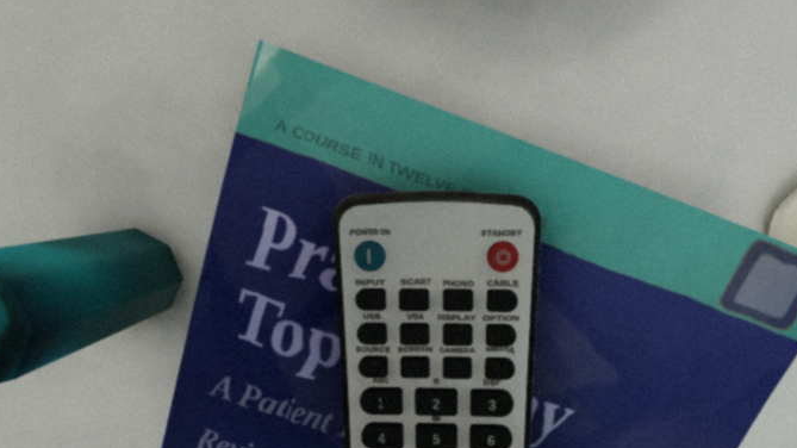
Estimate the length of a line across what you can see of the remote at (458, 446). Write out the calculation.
Physical size ≈ 4.8 cm
Edge pixels: (345, 446), (530, 446)
Size in the image = 530 − 345 = 185 px
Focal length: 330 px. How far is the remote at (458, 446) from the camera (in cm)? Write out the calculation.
Depth = focal length × physical size / size in the image = 330 × 4.8 / 185 = 8.6 cm
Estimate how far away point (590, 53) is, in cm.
12.7
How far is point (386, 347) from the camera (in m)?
0.082
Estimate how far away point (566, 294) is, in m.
0.099
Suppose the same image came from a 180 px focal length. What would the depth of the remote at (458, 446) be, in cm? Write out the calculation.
Depth = focal length × physical size / size in the image = 180 × 4.8 / 185 = 4.7 cm
